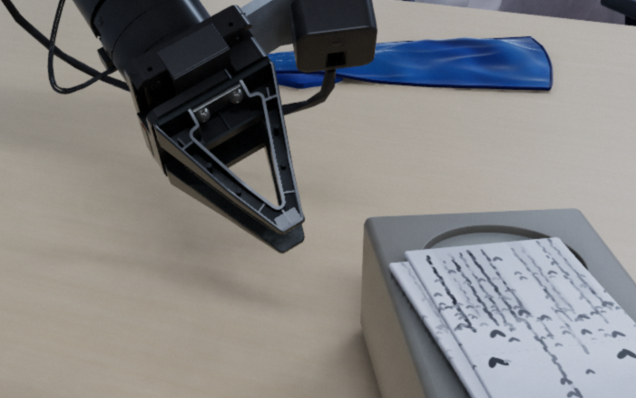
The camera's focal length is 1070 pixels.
Input: Tell me the distance between the blue cloth seen at (479, 69) and the white paper card seen at (554, 340). (in millimeters) Digits only.
Output: 549
Input: the camera and the blue cloth seen at (479, 69) more than 2000 millimeters apart? Reply YES or NO.
Output: NO
Input: Assess if the white paper card seen at (554, 340) is at a larger distance from the camera than the point at (200, 229). Reply YES or NO.
Output: NO
Input: How far is the point at (568, 263) from where the picture was taken in millimeters? Digits only.
Output: 518
Input: Tell me if the point at (530, 344) is farther away than the point at (433, 172). Reply YES or NO.
Output: NO
